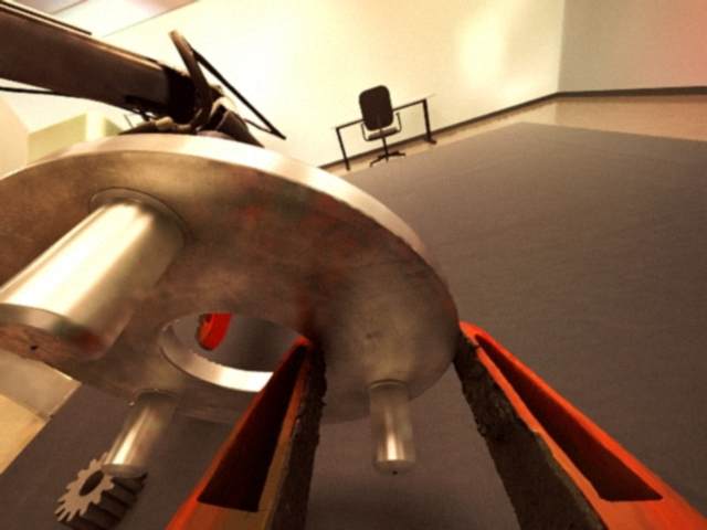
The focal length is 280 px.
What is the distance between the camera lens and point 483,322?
24.3 cm

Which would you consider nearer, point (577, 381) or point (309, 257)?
point (309, 257)

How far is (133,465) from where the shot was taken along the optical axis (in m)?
0.093

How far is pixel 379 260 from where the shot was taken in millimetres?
60

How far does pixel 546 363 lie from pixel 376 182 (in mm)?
577

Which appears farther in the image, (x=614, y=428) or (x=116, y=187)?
(x=614, y=428)

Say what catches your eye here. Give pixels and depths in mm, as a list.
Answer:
- silver carrier [107,297]: 39 mm

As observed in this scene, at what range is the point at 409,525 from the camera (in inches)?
5.78

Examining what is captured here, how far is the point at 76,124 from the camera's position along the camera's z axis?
0.130 meters

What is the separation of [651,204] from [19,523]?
0.655 meters

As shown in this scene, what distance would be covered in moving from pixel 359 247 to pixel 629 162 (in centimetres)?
56.4

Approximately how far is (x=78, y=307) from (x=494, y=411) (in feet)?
0.265

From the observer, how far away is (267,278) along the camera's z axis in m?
0.064

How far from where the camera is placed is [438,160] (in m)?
0.709

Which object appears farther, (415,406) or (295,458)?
(415,406)

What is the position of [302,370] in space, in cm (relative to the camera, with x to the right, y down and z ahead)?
(-1.4, 2.9, 7.5)

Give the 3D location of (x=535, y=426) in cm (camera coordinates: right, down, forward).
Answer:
(3.6, 3.2, 5.5)

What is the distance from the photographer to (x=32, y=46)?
332 millimetres
